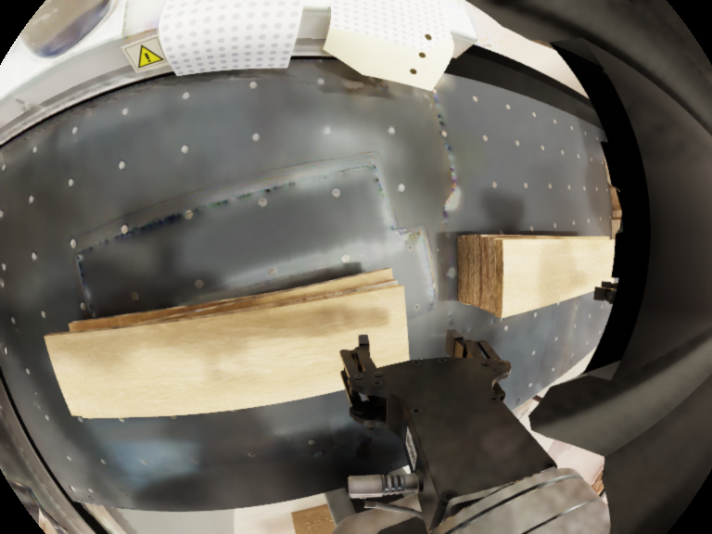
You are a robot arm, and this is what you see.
(1) Looking at this photo, what's the depth of the spot at (94, 406) in inches? Leave out the unit.
Solution: 6.6
(2) Report the depth value at the spot at (441, 399). Use inches. Leave out the unit.
Solution: 4.3
(3) Based on this photo, what's the distance between the plain light wood panel at (270, 342) and the spot at (441, 399) in inches? Leave out the unit.
Solution: 6.3
(4) Can you tell if the plain light wood panel at (270, 342) is more than 20 inches away from the camera? Return a boolean.
Solution: false
(5) Out of the spot at (80, 411) and the spot at (655, 294), which one is the farther away?
Solution: spot at (80, 411)
(6) Now find how far the spot at (80, 411) is from the spot at (136, 315). Use inches. Leave out the unit.
Solution: 5.2
(7) Depth estimate for the spot at (136, 315), please. Use inches. Leave out the unit.
Solution: 8.9
